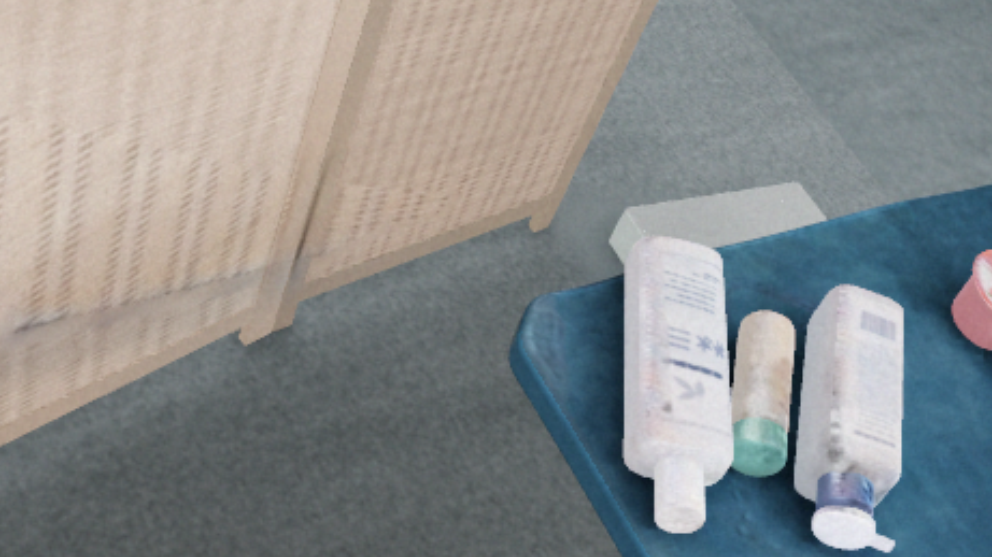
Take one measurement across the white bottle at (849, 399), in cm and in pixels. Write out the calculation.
Physical size ~ 6.8 cm
Edge pixels: (800, 395), (901, 404)
Size in pixels = sqrt((901 - 800)**2 + (404 - 395)**2) = 101 px
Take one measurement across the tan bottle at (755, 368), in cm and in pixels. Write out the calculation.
Physical size ~ 3.8 cm
Edge pixels: (734, 367), (791, 372)
Size in pixels = sqrt((791 - 734)**2 + (372 - 367)**2) = 57 px
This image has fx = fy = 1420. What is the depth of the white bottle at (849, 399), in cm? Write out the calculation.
Distance from the camera = focal length * physical size / size in pixels = 1420 * 6.8 / 101 = 95.6 cm
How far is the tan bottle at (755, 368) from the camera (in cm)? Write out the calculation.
Distance from the camera = focal length * physical size / size in pixels = 1420 * 3.8 / 57 = 94.7 cm
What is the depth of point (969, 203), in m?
1.19
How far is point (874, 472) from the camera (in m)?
0.89
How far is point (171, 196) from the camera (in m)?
1.41
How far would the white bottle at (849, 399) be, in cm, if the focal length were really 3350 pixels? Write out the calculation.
Distance from the camera = focal length * physical size / size in pixels = 3350 * 6.8 / 101 = 225.5 cm
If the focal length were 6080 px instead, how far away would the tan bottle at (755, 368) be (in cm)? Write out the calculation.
Distance from the camera = focal length * physical size / size in pixels = 6080 * 3.8 / 57 = 405.3 cm
